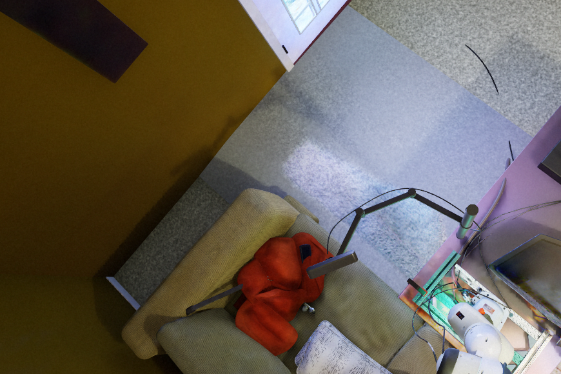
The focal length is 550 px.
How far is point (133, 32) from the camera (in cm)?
212.4
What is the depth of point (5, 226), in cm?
233.7
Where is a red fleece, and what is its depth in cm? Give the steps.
Pixel: (269, 313)
Opposite edges: (251, 337), (306, 232)
Size in the image = sqrt((306 - 251)^2 + (337 - 232)^2) = 119 px
Physical size ≈ 57.1 cm
Depth = focal length * physical size / size in the image = 550 * 57.1 / 119 = 263.9 cm
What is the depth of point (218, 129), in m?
3.198
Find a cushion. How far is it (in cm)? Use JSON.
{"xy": [206, 351], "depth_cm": 236.6}
